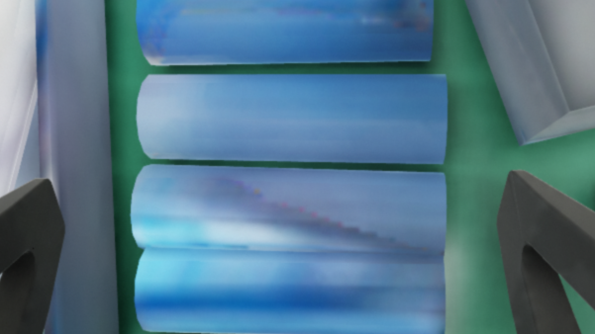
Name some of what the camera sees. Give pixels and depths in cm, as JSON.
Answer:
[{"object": "blue battery pack", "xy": [224, 267], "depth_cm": 16.6}]

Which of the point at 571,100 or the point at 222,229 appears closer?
the point at 571,100

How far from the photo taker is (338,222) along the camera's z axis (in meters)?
0.16

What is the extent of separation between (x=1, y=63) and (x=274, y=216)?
8.3 centimetres

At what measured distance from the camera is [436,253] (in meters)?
0.16

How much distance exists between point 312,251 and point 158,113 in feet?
0.18

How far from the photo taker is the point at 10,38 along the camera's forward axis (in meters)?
0.17

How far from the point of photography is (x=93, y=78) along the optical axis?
191 millimetres

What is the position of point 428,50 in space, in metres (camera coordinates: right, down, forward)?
(0.035, -0.032, 0.170)

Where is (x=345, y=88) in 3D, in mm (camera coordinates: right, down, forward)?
(13, -21, 167)

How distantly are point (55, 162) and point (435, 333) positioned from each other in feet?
0.35

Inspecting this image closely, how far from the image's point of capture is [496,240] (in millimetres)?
179

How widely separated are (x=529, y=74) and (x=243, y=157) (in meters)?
0.08

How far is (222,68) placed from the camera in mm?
197

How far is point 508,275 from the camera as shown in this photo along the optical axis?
0.393ft

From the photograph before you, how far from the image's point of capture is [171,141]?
0.17 m

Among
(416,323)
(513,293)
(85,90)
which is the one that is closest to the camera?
(513,293)

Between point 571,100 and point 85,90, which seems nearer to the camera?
point 571,100
